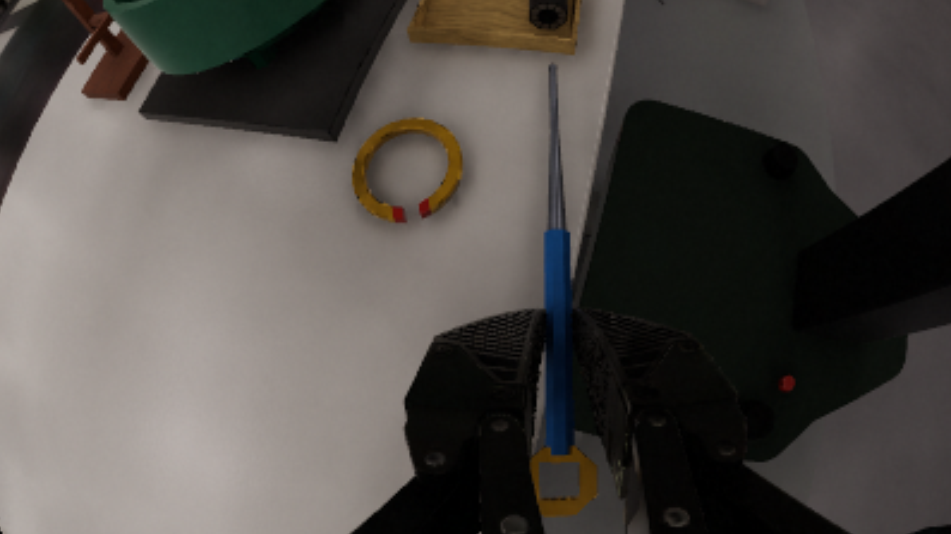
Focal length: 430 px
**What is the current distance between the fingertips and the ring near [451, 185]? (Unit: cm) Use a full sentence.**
The distance separating the ring near [451, 185] from the fingertips is 8.4 centimeters.

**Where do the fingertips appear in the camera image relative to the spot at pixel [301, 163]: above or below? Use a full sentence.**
In the camera image, the fingertips are below the spot at pixel [301, 163].

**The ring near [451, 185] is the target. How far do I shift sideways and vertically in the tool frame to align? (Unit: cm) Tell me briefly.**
Shift 4.8 centimeters to the left and 4.8 centimeters up.

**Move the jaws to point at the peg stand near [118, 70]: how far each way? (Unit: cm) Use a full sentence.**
The sideways and vertical offset from the gripper's axis to the peg stand near [118, 70] is 37.3 centimeters to the left and 15.6 centimeters up.

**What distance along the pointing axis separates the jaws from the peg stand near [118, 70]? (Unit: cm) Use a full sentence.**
Ignoring sideways offset, the peg stand near [118, 70] is ahead of the fingertips along the approach axis by 9.9 centimeters.

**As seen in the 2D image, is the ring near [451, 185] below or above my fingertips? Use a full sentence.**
The ring near [451, 185] appears above the fingertips in the 2D image.

